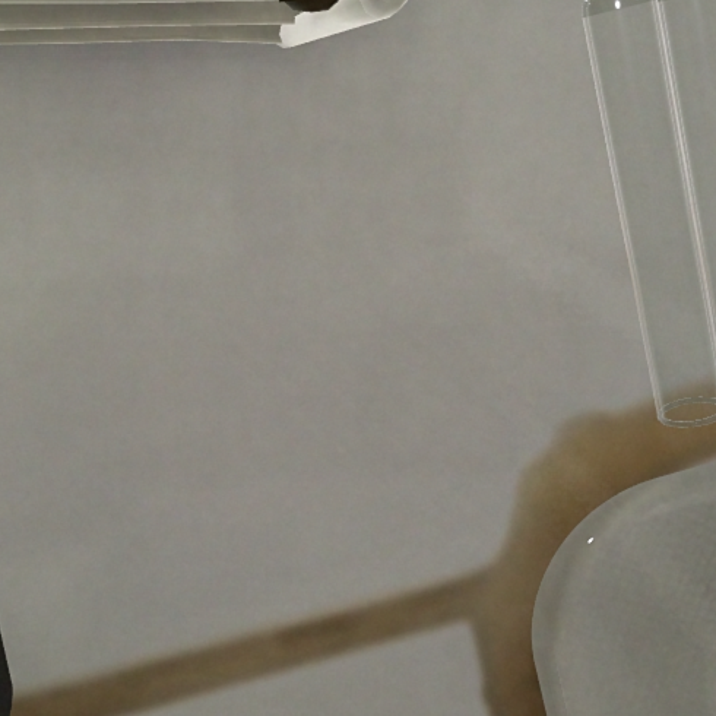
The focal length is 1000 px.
In the camera on the hand, the clear glass tube seen at (668, 276) is how much up or down from the gripper center line? -> 0.7 inches up
Shift the hand to face the spot at pixel (3, 22): how much over and up or down? -> 1.7 inches to the left, 2.4 inches up
Along the approach vector, what's the offset from the TCP to the clear glass tube seen at (668, 276)? -> 2.3 inches
If the gripper were to line up with the clear glass tube seen at (668, 276), would it shift left or right? -> right
How far forward, along the gripper's axis, is the spot at pixel (3, 22) from the tips of the jaws? -> 1.2 inches
